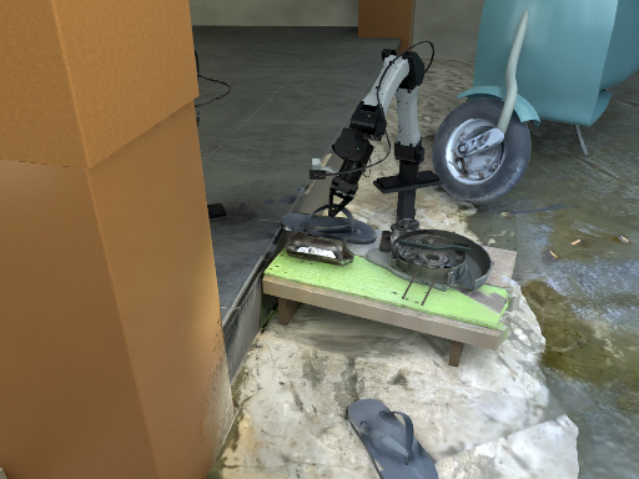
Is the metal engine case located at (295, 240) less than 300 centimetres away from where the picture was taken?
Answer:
yes
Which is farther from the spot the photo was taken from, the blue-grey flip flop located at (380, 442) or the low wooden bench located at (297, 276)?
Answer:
the low wooden bench
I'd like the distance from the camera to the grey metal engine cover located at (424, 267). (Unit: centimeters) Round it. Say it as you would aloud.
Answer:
one hundred thirty-six centimetres
